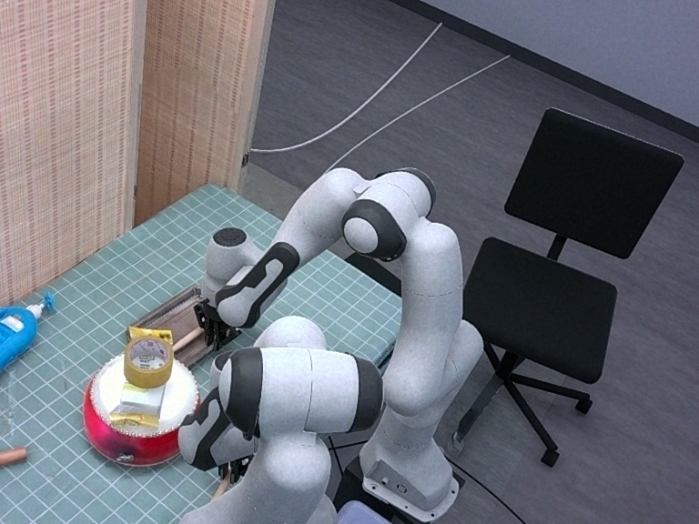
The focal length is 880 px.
How far apart, point to point, are the point at x=288, y=456 and the brown wooden rolling pin near x=22, y=451?
Options: 0.53 metres | 2.17 metres | 1.35 metres | 0.84 metres
0.84 metres
If you stretched a string from the point at x=323, y=245 straight to the office chair near x=592, y=161, how long would it be?
Options: 1.39 metres | 6.28 metres | 0.66 metres | 2.96 metres
1.39 metres
Please report the distance between the lens and the yellow tape roll near x=158, y=345.
Options: 1.76 metres | 1.10 metres
1.76 metres
The point at x=310, y=418 from the yellow tape roll near x=158, y=345, distance?
Options: 0.71 metres | 1.35 metres | 0.37 metres | 2.58 metres
0.71 metres
Identify whichever of the office chair near x=592, y=161 and the point at x=475, y=334 lies farther from the camera.
Options: the point at x=475, y=334 | the office chair near x=592, y=161
the office chair near x=592, y=161
